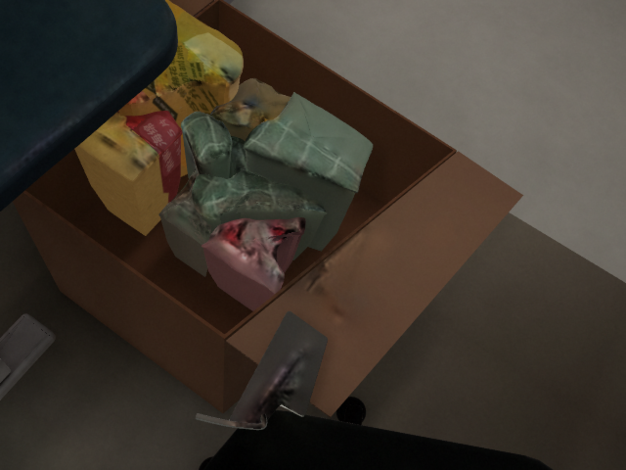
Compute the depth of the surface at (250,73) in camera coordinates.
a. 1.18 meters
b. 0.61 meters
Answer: a
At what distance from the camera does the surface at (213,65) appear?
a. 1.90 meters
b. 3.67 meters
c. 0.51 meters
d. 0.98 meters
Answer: d
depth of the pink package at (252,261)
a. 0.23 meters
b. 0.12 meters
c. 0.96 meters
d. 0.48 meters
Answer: c
